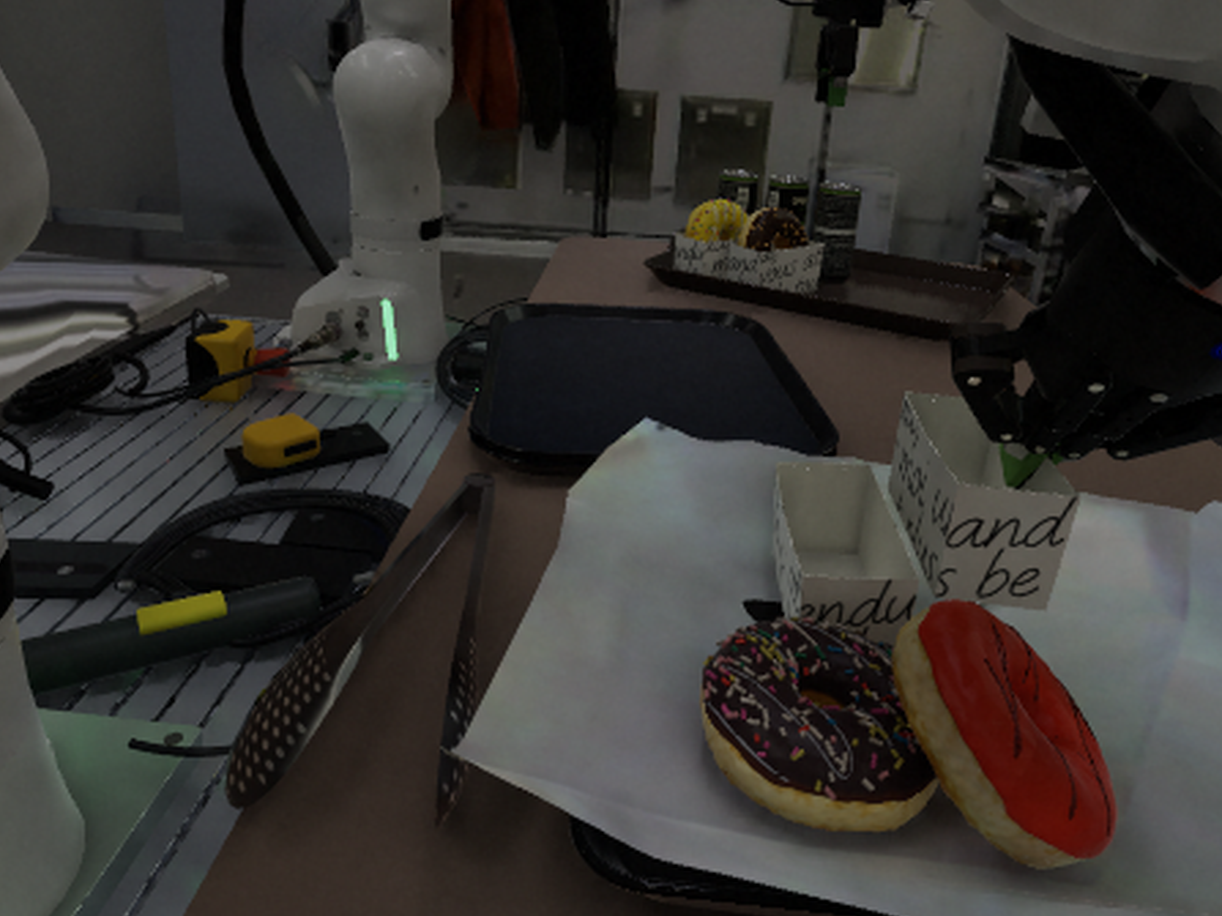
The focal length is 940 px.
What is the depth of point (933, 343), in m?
0.98
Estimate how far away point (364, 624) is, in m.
0.45
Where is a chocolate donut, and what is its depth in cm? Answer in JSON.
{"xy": [813, 731], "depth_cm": 34.3}
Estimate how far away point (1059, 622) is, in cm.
50.0
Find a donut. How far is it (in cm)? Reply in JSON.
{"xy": [1023, 723], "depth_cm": 32.2}
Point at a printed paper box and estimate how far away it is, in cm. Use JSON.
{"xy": [966, 526], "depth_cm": 40.4}
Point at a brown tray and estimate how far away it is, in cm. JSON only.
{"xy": [947, 293], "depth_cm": 116.1}
